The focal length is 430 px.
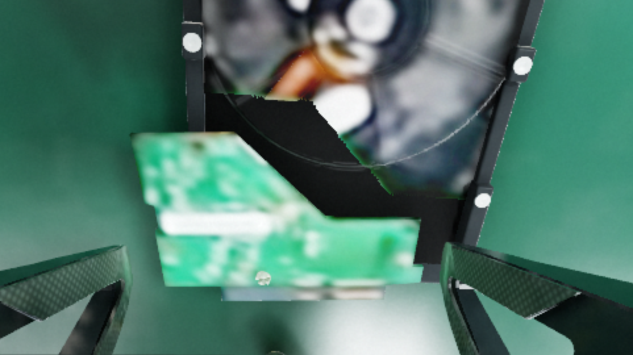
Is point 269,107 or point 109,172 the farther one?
point 109,172

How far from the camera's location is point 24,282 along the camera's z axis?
0.076 metres

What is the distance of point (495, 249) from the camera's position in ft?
0.616

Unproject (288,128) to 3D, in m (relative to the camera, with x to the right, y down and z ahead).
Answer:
(-0.009, -0.016, 0.134)

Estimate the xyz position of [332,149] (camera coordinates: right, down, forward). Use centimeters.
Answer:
(0.5, -0.9, 13.8)

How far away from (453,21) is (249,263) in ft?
0.333

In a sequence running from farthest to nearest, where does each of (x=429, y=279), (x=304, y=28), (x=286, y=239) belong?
(x=429, y=279) → (x=286, y=239) → (x=304, y=28)

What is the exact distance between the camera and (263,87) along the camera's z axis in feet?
0.421

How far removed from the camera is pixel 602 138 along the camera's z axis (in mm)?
169

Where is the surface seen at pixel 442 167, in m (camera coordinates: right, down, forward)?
(0.042, -0.003, 0.147)

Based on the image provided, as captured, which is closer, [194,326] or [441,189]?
[441,189]

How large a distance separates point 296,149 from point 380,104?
3.0 cm

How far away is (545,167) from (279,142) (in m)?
0.108

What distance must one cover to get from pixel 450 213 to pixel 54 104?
0.148 m

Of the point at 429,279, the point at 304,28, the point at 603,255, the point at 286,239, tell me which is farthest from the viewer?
the point at 603,255

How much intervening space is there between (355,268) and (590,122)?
0.340 ft

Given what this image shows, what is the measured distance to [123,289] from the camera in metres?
0.119

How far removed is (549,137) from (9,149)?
20.5 cm

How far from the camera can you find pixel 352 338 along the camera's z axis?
0.205m

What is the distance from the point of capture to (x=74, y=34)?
0.461ft

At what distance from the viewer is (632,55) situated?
15.6cm

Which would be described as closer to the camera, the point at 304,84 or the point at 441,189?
the point at 304,84

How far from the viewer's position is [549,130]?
0.166 m
